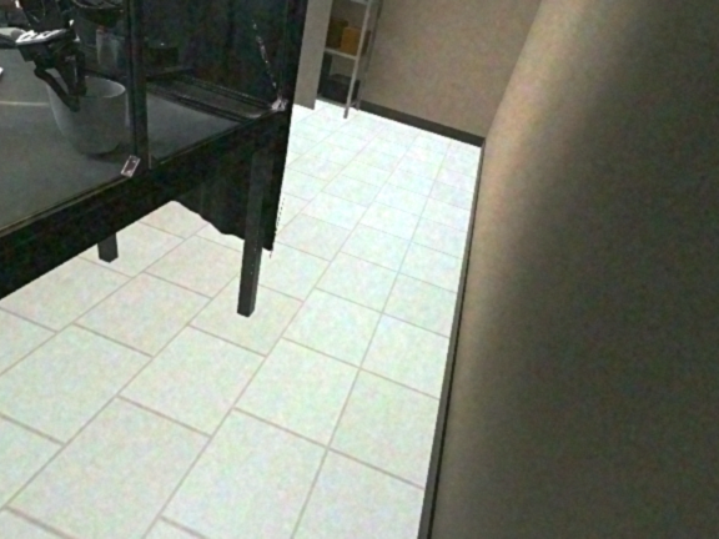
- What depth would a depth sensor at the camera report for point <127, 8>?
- Point <127, 8> is at a depth of 61.6 cm.
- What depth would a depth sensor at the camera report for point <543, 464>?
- Point <543, 464> is at a depth of 61.4 cm.
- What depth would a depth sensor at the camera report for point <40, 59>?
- Point <40, 59> is at a depth of 64.3 cm.
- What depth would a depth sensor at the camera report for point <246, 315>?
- Point <246, 315> is at a depth of 162.7 cm.
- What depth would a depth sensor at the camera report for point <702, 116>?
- Point <702, 116> is at a depth of 54.0 cm.
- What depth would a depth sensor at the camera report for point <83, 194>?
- Point <83, 194> is at a depth of 65.2 cm.
